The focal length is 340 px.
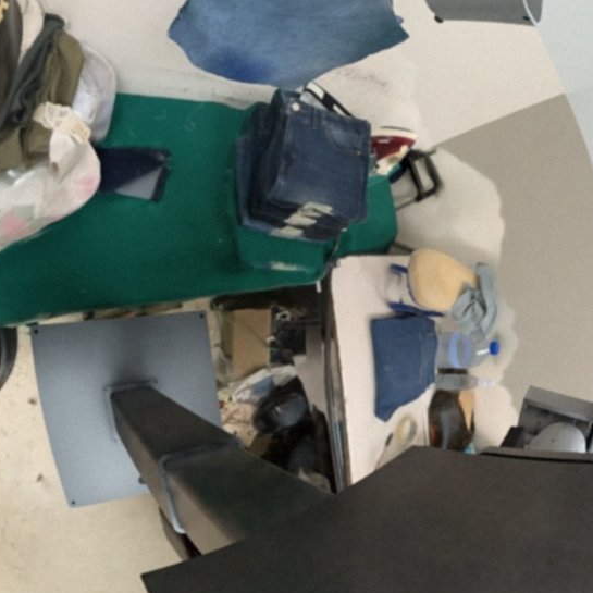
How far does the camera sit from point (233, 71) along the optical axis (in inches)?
16.70

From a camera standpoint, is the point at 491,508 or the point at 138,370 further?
the point at 138,370

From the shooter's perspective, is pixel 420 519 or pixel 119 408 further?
pixel 119 408

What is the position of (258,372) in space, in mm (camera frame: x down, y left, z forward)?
(267, 131, 1169)

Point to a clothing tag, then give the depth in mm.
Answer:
[56,116], 326 mm

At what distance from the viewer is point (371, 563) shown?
171 millimetres

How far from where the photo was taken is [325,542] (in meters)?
0.20

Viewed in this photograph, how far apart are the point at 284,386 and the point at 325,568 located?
0.96m

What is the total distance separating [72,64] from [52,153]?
17.1 cm

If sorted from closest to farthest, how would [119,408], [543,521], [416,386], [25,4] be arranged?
1. [543,521]
2. [25,4]
3. [119,408]
4. [416,386]

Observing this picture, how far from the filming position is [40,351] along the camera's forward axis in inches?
30.01

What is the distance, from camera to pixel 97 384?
856mm

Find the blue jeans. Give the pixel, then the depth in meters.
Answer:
[410, 341], 0.953 meters

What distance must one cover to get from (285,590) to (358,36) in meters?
0.56

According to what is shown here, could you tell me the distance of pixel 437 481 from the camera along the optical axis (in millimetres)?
257

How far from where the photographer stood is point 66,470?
75.4 cm

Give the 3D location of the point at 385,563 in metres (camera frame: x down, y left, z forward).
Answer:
(0.172, -0.059, 0.168)

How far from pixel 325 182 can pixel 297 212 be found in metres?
0.09

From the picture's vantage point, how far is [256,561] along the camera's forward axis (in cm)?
18.4
